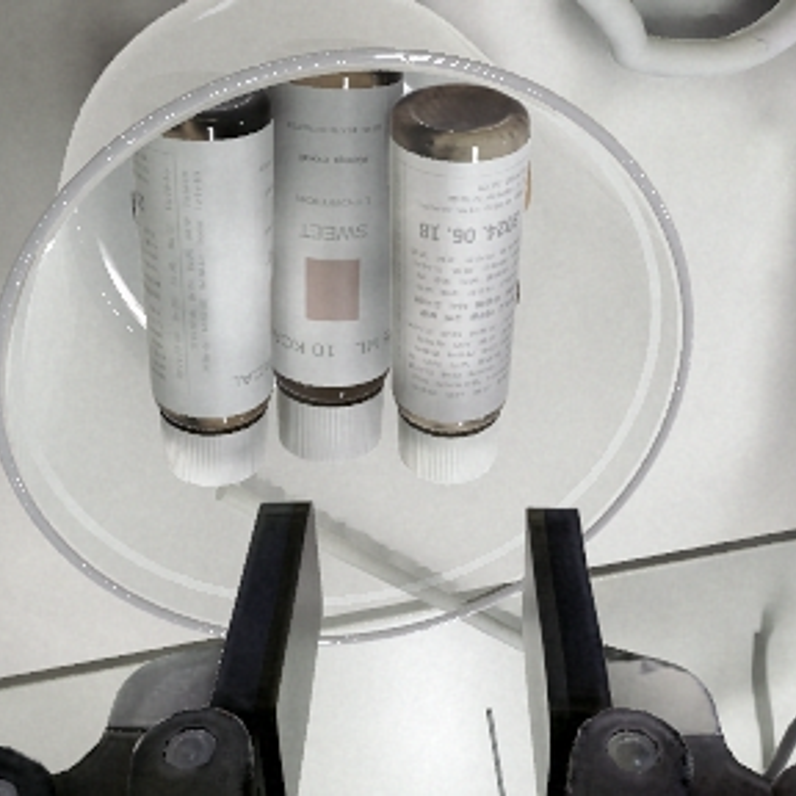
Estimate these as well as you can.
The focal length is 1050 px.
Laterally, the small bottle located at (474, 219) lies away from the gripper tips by 0.9 centimeters right.
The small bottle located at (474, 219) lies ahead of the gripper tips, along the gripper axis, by 4.9 centimeters.
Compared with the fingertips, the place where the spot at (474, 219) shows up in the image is higher.
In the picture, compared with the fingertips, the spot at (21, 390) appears higher.
